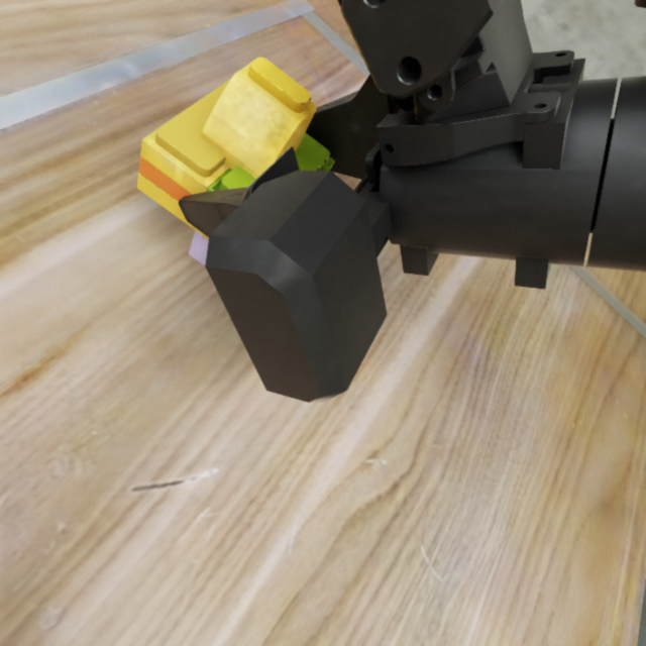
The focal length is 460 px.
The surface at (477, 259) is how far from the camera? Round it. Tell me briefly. Its depth is about 38 cm.
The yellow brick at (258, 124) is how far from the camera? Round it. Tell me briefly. Its depth is about 19 cm.
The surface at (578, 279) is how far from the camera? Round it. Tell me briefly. Its depth is about 43 cm.
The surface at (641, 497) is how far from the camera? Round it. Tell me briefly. Its depth is about 34 cm.
